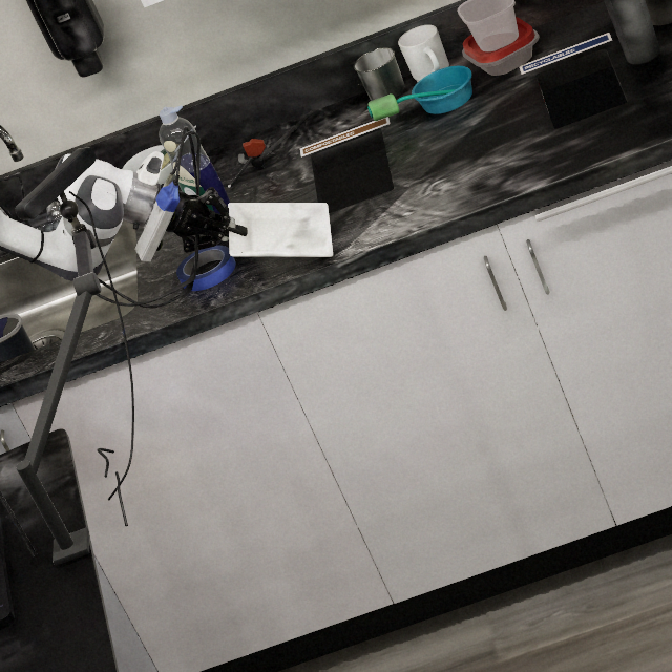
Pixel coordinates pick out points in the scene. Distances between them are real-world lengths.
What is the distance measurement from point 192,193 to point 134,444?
1.545 feet

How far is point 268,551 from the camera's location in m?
4.635

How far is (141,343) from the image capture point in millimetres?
4362

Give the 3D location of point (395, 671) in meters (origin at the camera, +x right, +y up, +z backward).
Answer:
(0.115, -0.650, -4.758)

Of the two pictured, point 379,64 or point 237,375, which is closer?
point 237,375

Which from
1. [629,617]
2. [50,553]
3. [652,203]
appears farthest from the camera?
[629,617]

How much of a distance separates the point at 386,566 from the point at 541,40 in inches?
41.29

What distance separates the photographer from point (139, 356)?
14.393ft

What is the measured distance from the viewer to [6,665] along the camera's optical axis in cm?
371.8

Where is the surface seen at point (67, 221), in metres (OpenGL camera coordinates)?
(-0.458, 0.196, -4.191)

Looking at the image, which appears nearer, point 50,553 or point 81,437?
point 50,553

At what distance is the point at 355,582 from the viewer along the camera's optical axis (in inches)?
184.62

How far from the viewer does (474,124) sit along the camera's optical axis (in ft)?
14.879

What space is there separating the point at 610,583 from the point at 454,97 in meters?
0.985

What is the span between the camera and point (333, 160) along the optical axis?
4678mm

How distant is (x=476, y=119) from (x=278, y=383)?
24.32 inches

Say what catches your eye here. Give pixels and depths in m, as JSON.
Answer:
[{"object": "white rectangular dish", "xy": [305, 229], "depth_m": 4.383}, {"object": "red lidded food tub", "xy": [518, 51], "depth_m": 4.609}, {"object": "cabinet door", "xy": [443, 448], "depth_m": 4.544}, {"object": "grey cup", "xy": [371, 67], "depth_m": 4.772}]

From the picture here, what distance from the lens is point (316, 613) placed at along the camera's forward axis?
472.1cm
